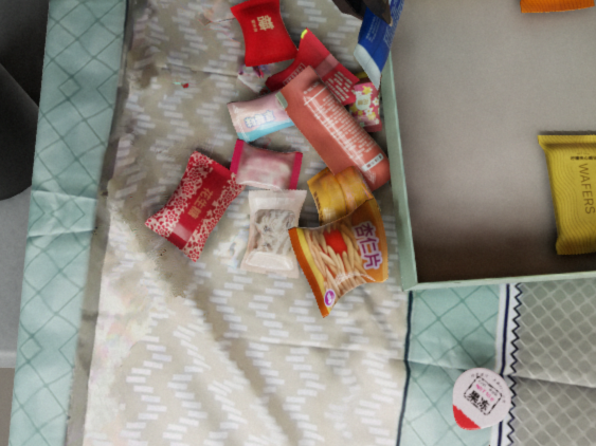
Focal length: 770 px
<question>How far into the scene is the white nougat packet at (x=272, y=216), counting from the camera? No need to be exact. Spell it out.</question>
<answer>Sixty-three centimetres</answer>
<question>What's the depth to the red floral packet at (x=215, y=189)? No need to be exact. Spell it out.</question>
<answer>Sixty-three centimetres</answer>
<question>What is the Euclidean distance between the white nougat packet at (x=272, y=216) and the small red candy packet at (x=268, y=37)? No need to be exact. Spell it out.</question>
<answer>Fifteen centimetres</answer>
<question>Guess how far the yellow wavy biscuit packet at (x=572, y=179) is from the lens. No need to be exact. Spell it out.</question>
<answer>Sixty-four centimetres</answer>
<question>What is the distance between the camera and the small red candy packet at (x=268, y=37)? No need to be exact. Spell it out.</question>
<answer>Sixty-six centimetres</answer>
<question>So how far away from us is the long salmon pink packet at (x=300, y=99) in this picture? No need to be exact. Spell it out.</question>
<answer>Sixty-three centimetres</answer>
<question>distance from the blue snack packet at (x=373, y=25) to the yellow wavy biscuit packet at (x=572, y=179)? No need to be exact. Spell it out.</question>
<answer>Twenty-two centimetres</answer>
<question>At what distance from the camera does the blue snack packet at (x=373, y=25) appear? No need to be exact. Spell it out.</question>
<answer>Fifty-six centimetres</answer>
